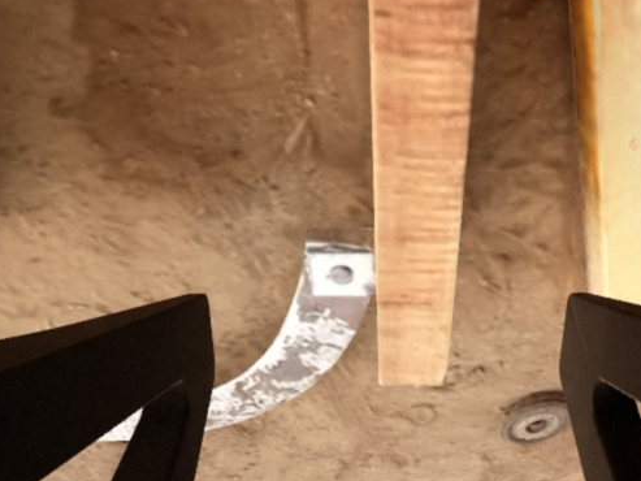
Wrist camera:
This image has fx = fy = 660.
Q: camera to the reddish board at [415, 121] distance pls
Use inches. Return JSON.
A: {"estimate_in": 7.3}
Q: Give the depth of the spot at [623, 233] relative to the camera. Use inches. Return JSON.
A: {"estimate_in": 12.5}
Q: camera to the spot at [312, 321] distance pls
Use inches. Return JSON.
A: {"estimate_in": 12.6}
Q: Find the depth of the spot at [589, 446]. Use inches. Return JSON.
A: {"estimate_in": 3.4}
